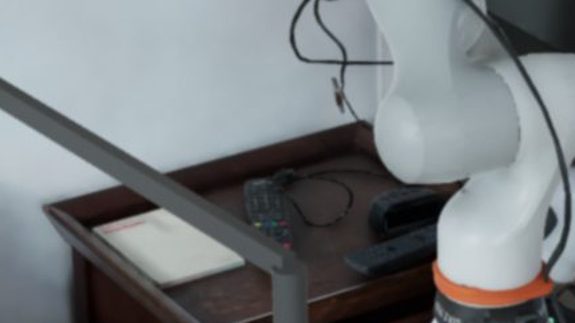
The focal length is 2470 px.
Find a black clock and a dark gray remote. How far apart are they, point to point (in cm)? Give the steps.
Black clock: pixel (391, 208), depth: about 323.7 cm
Dark gray remote: pixel (412, 244), depth: about 318.2 cm
Offset in the image plane: about 5.3 cm
Depth offset = 323.7 - 318.2 = 5.5 cm
Total distance = sqrt(offset in the image plane^2 + depth offset^2) = sqrt(5.3^2 + 5.5^2) = 7.6 cm
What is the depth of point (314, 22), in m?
3.46
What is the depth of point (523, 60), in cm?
254.2
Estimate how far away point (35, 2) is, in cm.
320.2
